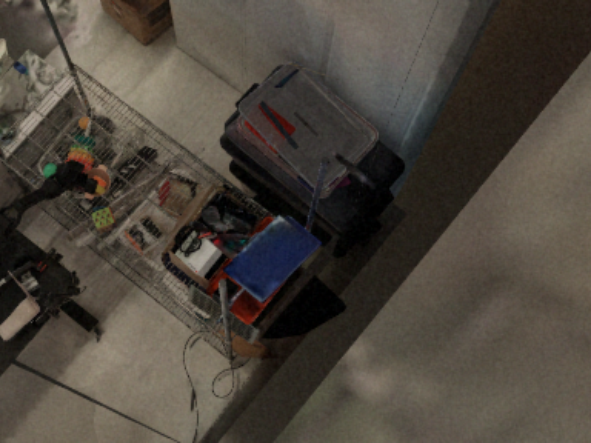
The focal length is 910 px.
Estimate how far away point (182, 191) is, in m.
3.879
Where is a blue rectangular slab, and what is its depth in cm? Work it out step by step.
Location: (277, 246)
Opposite edges: (253, 238), (290, 275)
Size in pixels = sqrt((290 - 253)**2 + (275 - 238)**2) = 52 px
Physical size ~ 18.9 cm
Depth = focal length * physical size / size in pixels = 910 * 18.9 / 52 = 330.8 cm
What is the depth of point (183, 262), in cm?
354.6
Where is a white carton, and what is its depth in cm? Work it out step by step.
Location: (207, 260)
Opposite edges: (188, 265), (209, 240)
Size in pixels = sqrt((209 - 188)**2 + (265 - 240)**2) = 33 px
Physical size ~ 12.7 cm
Depth = focal length * physical size / size in pixels = 910 * 12.7 / 33 = 350.2 cm
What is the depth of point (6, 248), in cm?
374.9
